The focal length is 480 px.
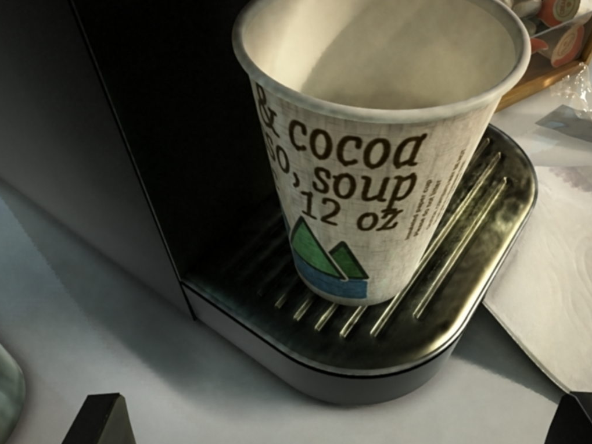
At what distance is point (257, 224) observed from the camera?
24.7 cm

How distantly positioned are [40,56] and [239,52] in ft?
0.248

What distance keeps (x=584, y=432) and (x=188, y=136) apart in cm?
15.8

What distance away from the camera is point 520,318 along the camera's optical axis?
0.767 ft

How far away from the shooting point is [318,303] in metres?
0.215

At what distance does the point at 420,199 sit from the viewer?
0.153 metres

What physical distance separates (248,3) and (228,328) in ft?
0.475

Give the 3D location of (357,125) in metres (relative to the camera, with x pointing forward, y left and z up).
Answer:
(0.125, -0.016, 0.025)

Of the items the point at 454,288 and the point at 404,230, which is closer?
the point at 404,230

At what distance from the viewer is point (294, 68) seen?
188 millimetres

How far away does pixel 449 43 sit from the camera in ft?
0.579

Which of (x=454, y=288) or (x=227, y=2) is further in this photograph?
(x=454, y=288)

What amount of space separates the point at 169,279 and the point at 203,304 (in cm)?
2.1

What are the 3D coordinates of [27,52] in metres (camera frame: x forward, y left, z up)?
(0.170, 0.093, 0.058)

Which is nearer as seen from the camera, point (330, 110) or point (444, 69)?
point (330, 110)

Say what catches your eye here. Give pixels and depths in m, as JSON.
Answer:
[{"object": "coffee cup", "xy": [373, 163], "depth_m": 0.135}]

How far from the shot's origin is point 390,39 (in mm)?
189

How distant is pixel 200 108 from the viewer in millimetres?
189
